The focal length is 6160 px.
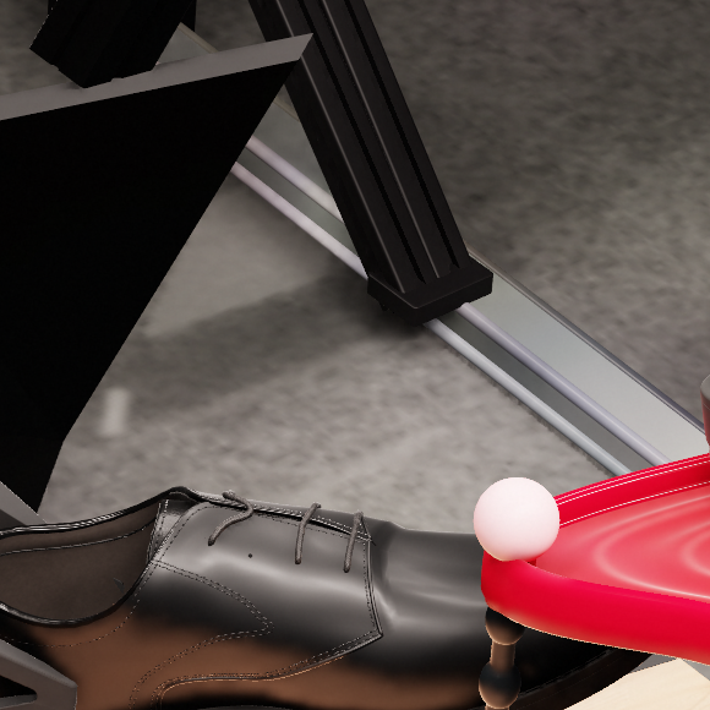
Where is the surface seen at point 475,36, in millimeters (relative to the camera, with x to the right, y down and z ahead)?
(85, -226, 4362)

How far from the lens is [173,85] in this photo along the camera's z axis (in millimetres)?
3530

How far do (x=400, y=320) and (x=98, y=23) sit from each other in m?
0.582

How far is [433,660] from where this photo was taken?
2351mm

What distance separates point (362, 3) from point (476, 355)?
24.3 centimetres

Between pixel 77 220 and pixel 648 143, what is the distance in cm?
79.2

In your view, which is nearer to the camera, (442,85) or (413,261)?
(413,261)

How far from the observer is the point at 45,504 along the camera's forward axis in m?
3.892

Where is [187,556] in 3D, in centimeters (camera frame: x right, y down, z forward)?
(-6.4, 7.7, 236.1)

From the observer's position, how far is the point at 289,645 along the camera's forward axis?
2356 mm

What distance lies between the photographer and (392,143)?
4.037 m

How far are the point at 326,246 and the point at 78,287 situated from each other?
1.795 feet

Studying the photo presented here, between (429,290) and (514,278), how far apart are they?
120 millimetres

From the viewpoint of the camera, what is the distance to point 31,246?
356.4cm

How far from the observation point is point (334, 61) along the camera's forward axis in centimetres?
402.7

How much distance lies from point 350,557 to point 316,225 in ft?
5.865

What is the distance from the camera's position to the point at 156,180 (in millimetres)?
3572

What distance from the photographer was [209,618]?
92.78 inches

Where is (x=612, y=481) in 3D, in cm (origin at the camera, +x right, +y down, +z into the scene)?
(9.5, 4.7, 227.4)
